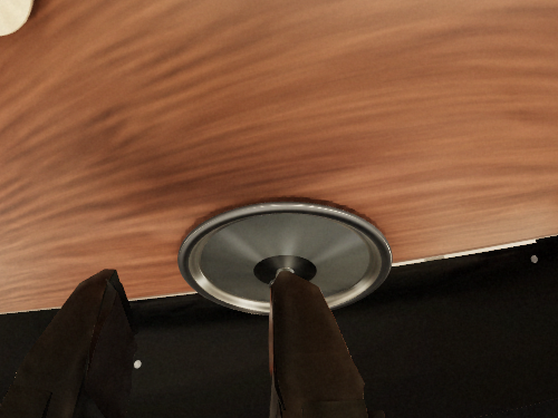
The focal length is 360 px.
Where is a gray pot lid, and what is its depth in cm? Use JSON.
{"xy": [237, 250], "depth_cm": 15.5}
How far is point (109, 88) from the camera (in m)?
0.090
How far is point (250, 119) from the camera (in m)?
0.100
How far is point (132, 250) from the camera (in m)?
0.162
